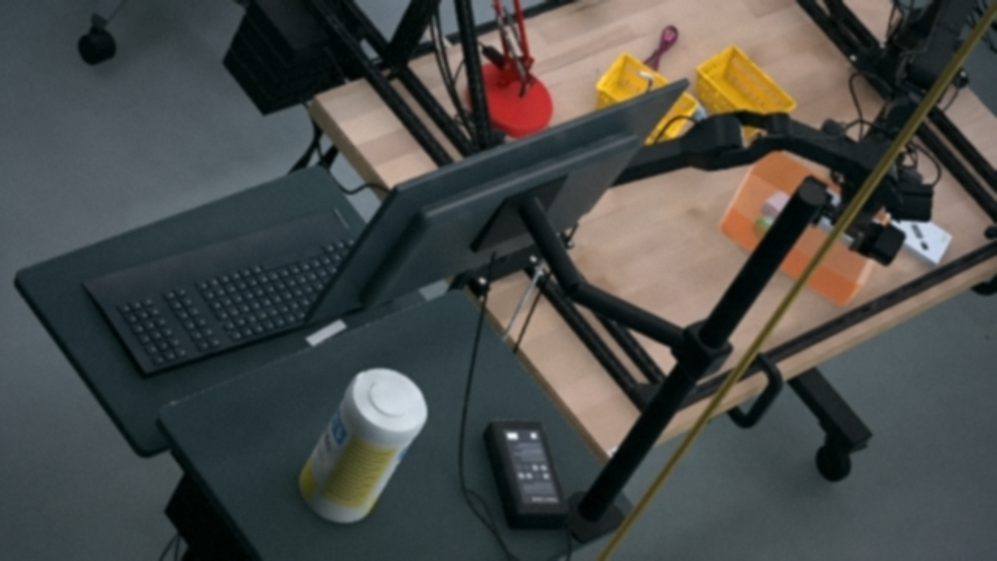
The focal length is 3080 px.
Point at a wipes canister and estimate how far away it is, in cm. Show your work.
Pixel: (365, 451)
Edge pixels: (328, 424), (395, 466)
Apparent size = √((395 - 328)² + (466 - 424)²) = 79 px
Real size ≈ 10.4 cm
Depth = focal length · real size / apparent size = 3080 · 10.4 / 79 = 405.5 cm
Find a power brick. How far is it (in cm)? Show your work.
Pixel: (525, 455)
Edge pixels: (495, 483), (556, 466)
Apparent size = √((556 - 495)² + (483 - 466)²) = 63 px
Real size ≈ 9.0 cm
Depth = focal length · real size / apparent size = 3080 · 9.0 / 63 = 440.0 cm
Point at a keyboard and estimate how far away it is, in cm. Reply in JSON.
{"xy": [165, 314], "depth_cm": 434.5}
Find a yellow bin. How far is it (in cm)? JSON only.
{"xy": [729, 97], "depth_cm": 520.9}
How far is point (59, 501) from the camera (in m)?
5.174
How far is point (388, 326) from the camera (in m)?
4.401
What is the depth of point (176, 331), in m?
4.332
